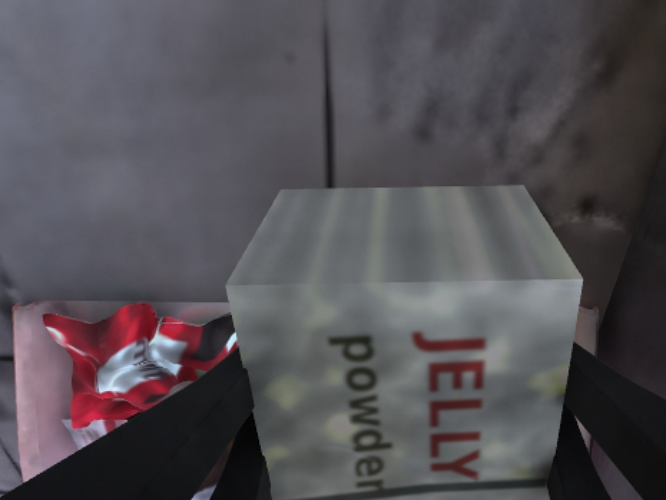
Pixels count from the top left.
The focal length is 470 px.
how far apart the point at [563, 323] and the small carton @ [466, 371]
[1] 1.3 inches
[2] 0.8 inches
[2] 0.8 inches
If you measured from the camera, would the point at [540, 447] or the point at [191, 480] be closer?
[1] the point at [540, 447]
[2] the point at [191, 480]
[2] the point at [191, 480]
Between the point at [563, 323] and the point at [247, 462], which is nearer the lens?
[1] the point at [247, 462]
[2] the point at [563, 323]
[2] the point at [563, 323]
Find the depth of the small carton @ [466, 371].
[1] 3.3 inches
[2] 9.1 inches
[3] 6.5 inches
[4] 4.6 inches
[1] 3.3 inches
Report the depth value at the point at [264, 400].
[1] 3.7 inches
[2] 2.5 inches
[3] 5.4 inches
[1] 3.7 inches
How distant is the point at [494, 494] from the point at [540, 447]?
[1] 0.3 inches
[2] 0.2 inches
[3] 0.7 inches
[4] 0.1 inches
[3] 0.7 inches
